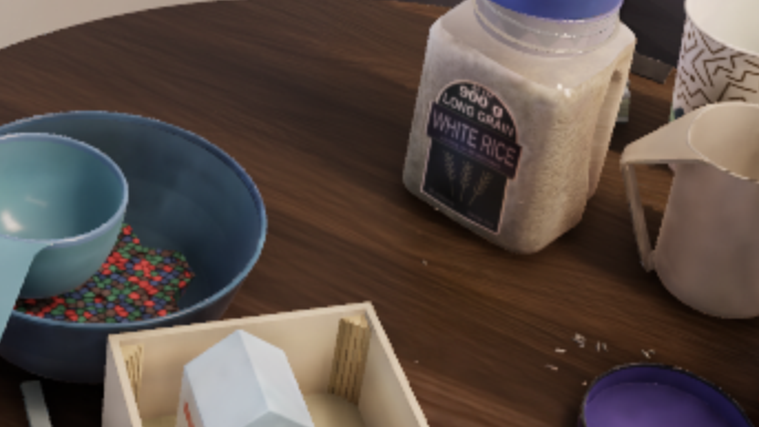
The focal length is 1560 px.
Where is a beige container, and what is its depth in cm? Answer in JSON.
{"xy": [757, 175], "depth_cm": 93.3}
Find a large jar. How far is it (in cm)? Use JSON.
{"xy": [496, 111], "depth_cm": 88.5}
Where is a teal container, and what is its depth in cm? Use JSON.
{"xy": [47, 231], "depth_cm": 84.6}
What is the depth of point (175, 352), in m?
0.748
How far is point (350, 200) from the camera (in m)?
0.946
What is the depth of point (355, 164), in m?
0.977
